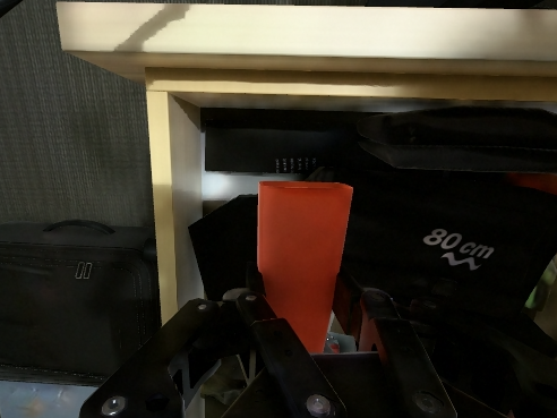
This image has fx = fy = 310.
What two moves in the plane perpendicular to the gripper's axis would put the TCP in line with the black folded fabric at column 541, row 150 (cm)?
It's 14.3 cm right and 6.7 cm up.
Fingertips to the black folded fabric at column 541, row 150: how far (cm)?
About 15.8 cm from the black folded fabric.
